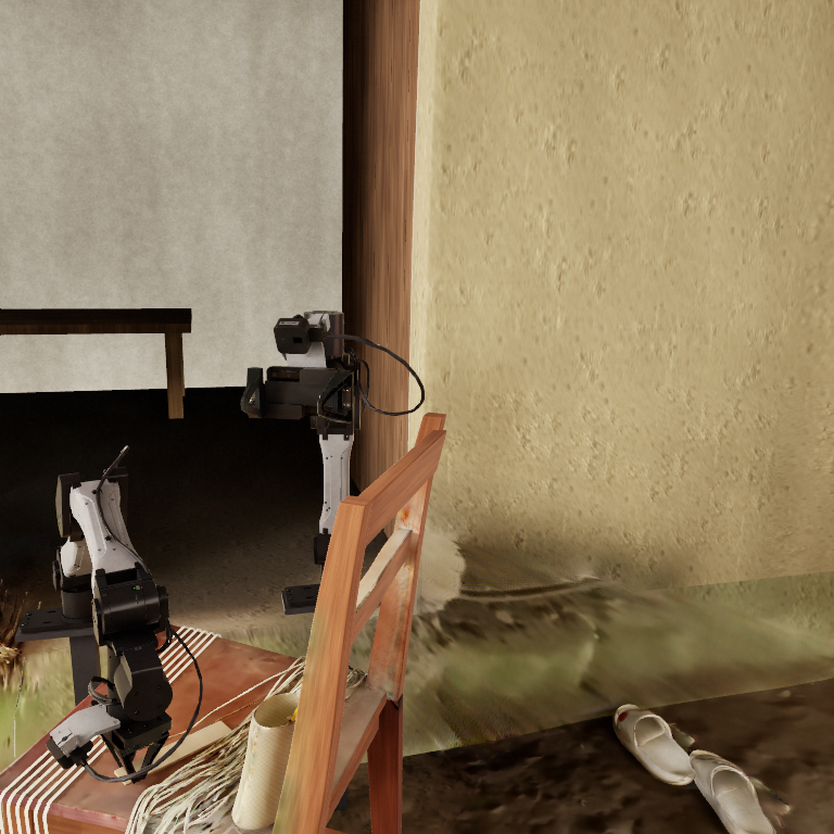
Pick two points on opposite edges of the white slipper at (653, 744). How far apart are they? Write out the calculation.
Actual span ≈ 10.9 cm
Opposite edges: (638, 760), (670, 729)
Span in pixels = √((670 - 638)² + (760 - 729)²) = 45 px
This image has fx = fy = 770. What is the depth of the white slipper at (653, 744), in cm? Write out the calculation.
Distance from the camera = focal length · actual span / span in pixels = 770 · 10.9 / 45 = 186.5 cm
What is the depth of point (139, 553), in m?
2.007
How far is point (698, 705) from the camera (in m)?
1.988
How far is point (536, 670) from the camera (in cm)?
186.1
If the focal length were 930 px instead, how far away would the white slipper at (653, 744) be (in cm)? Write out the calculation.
Distance from the camera = focal length · actual span / span in pixels = 930 · 10.9 / 45 = 225.3 cm
